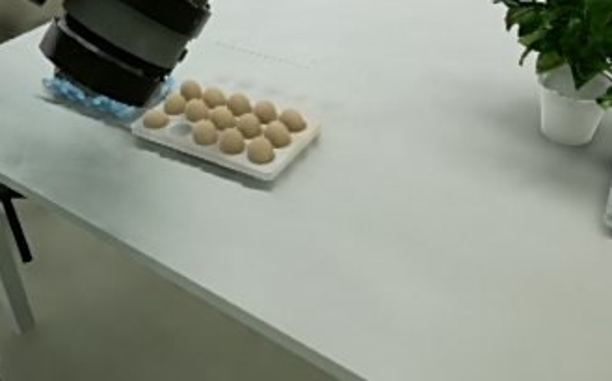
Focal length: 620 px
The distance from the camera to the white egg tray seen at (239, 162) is 37.5 in.
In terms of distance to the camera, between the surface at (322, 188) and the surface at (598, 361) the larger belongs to the surface at (322, 188).
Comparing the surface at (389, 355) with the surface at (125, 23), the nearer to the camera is the surface at (125, 23).
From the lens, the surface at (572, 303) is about 31.0 in away.
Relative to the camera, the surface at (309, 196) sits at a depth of 36.8 in.
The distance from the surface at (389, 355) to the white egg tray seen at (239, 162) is 14.6 in.
